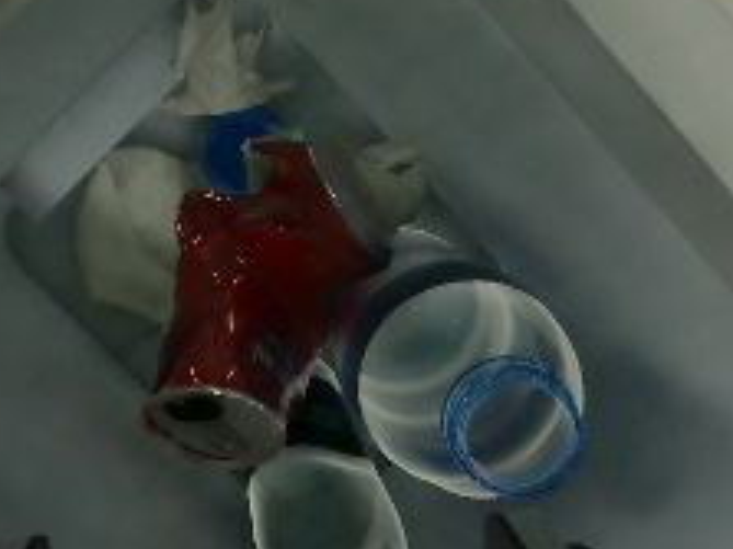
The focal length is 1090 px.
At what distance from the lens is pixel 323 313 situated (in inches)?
16.11

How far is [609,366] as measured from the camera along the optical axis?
41.0 cm

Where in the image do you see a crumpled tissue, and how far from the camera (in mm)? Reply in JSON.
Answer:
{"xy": [198, 34], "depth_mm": 368}

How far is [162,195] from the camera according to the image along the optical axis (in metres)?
0.448

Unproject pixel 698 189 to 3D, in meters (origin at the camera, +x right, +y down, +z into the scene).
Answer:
(0.048, -0.012, 0.167)

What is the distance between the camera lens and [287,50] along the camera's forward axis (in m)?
0.473

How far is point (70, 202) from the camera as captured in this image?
18.46 inches

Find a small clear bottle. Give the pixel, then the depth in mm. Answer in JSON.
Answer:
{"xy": [307, 547], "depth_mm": 365}

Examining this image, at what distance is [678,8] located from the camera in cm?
15.2

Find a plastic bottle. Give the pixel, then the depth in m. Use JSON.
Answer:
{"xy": [474, 343], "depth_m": 0.304}

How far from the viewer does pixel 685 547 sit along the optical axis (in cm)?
31.8

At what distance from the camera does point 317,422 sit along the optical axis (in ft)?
1.408

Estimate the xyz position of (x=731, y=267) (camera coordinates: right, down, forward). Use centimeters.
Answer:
(5.9, -0.1, 18.5)

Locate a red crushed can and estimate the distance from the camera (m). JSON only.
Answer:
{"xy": [235, 336], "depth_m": 0.379}
